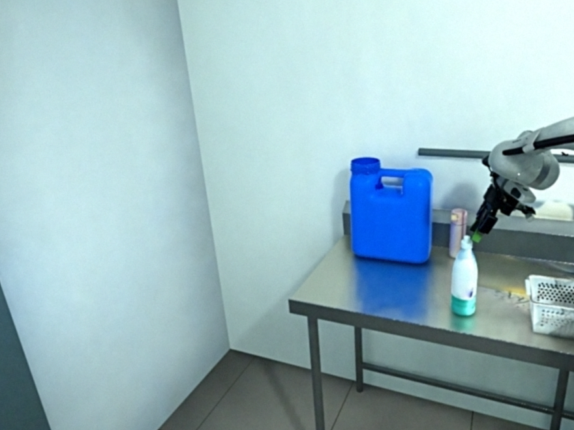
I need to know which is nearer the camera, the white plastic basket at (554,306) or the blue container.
the white plastic basket

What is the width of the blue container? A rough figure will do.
0.3 m

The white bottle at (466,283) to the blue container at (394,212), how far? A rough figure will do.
0.4 m

